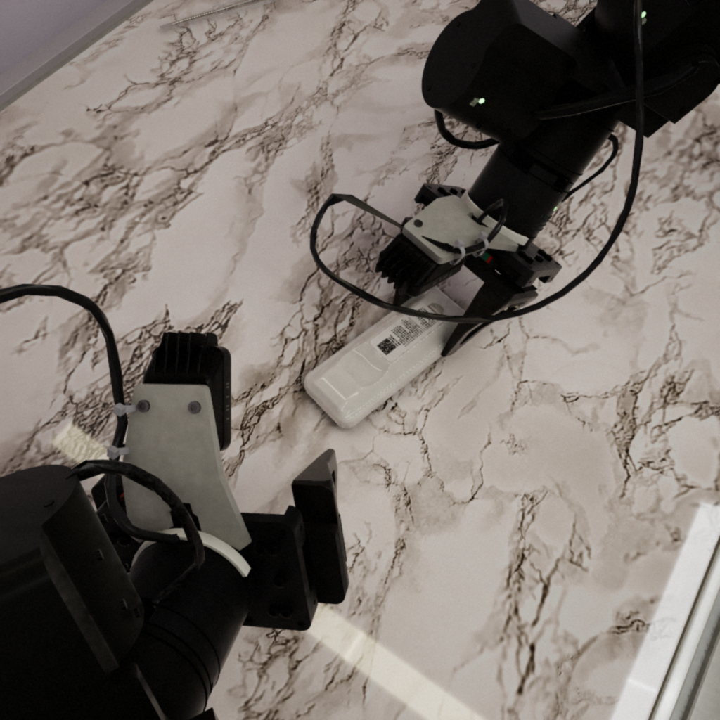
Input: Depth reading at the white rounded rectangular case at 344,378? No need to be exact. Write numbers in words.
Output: forty-nine centimetres
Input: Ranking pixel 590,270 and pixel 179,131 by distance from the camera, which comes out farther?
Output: pixel 179,131
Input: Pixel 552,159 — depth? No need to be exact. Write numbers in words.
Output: forty-four centimetres
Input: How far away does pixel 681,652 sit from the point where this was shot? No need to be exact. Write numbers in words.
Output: forty-four centimetres
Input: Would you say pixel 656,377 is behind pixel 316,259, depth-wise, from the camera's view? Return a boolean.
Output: true
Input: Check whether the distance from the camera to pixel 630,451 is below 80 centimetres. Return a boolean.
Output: true
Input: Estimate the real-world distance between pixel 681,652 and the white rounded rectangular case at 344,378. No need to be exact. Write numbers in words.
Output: twenty-eight centimetres
